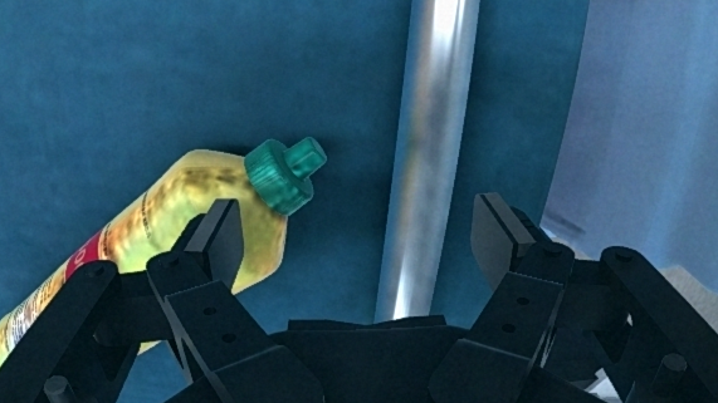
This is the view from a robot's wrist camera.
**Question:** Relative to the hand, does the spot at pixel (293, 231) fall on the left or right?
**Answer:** Left

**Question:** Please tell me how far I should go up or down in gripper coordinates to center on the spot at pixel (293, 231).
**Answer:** 4.0 centimetres down

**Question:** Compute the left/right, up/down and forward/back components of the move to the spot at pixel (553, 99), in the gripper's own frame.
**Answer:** 10.0 centimetres to the right, then 2.6 centimetres up, then 7.2 centimetres forward

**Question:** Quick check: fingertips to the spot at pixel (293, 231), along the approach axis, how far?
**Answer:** 6.8 centimetres

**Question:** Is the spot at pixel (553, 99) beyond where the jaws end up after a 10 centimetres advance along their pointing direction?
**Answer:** No

